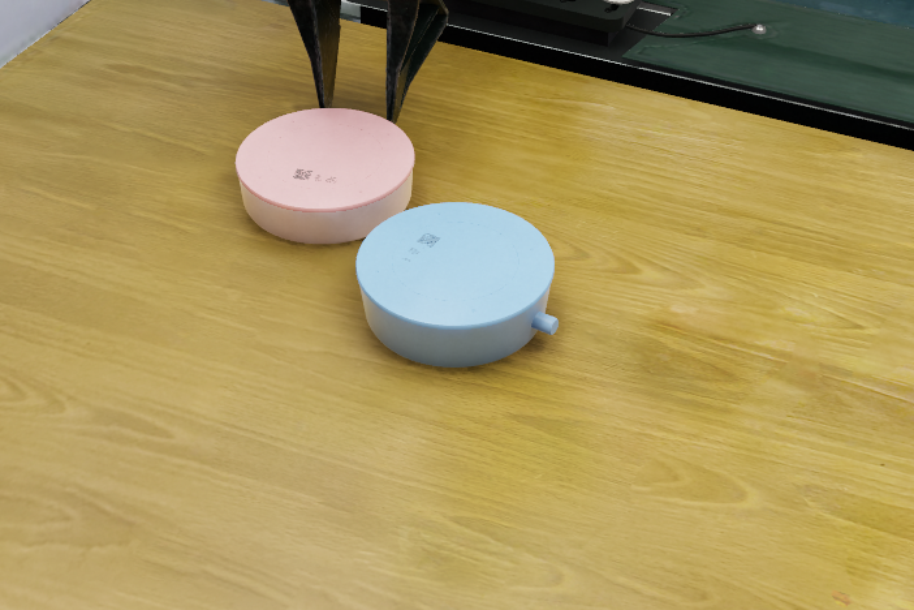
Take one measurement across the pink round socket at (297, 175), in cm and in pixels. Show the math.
Real span ~ 10.0 cm
Opposite edges: (236, 175), (412, 175)
Span in pixels = 412 - 236 = 176 px
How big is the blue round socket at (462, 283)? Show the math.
Real span ~ 10.0 cm
Opposite edges: (360, 290), (553, 278)
Span in pixels = sqrt((553 - 360)**2 + (290 - 278)**2) = 193 px
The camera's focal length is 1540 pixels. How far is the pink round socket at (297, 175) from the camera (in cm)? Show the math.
Distance = focal length * real span / span in pixels = 1540 * 10.0 / 176 = 87.5 cm
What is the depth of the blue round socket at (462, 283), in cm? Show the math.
Distance = focal length * real span / span in pixels = 1540 * 10.0 / 193 = 79.8 cm
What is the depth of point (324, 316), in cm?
83.1
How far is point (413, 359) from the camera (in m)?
0.800
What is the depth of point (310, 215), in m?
0.864
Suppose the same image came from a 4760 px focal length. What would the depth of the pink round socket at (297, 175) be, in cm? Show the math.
Distance = focal length * real span / span in pixels = 4760 * 10.0 / 176 = 270.5 cm
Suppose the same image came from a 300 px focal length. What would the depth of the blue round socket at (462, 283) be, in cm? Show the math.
Distance = focal length * real span / span in pixels = 300 * 10.0 / 193 = 15.5 cm
